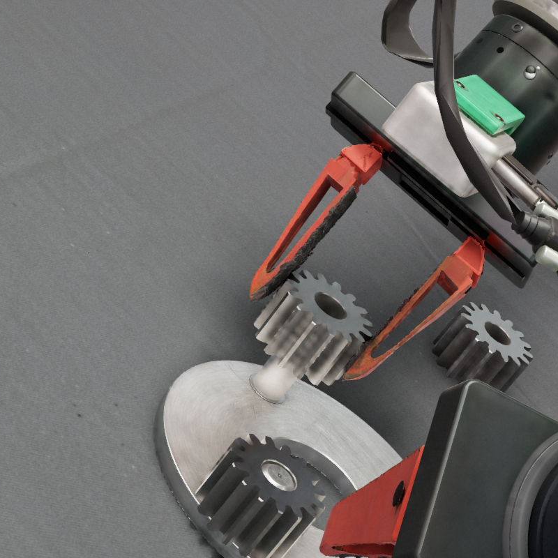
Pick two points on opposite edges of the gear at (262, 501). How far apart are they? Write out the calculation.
Physical span ~ 4.2 cm
Endpoints: (216, 463), (303, 534)
Span in the image = sqrt((303 - 216)**2 + (534 - 463)**2) = 112 px
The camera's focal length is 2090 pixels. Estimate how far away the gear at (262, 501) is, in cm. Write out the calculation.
Depth = focal length * physical span / span in the image = 2090 * 4.2 / 112 = 78.4 cm
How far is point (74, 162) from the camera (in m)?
0.930
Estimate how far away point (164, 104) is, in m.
1.025
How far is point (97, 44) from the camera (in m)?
1.030
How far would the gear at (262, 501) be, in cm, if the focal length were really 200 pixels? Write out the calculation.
Depth = focal length * physical span / span in the image = 200 * 4.2 / 112 = 7.5 cm
